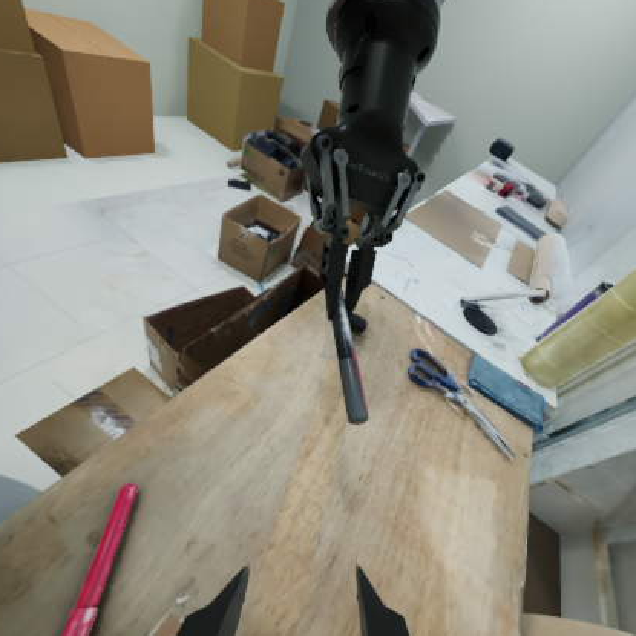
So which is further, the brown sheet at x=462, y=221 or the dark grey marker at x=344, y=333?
the brown sheet
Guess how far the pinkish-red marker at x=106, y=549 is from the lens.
about 20 cm
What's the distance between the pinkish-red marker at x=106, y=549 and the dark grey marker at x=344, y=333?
about 25 cm
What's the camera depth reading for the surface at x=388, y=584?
about 25 cm
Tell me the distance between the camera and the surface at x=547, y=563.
about 43 cm
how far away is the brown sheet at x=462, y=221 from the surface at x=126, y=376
about 117 cm
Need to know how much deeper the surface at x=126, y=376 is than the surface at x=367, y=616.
about 61 cm
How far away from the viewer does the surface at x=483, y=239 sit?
about 112 cm
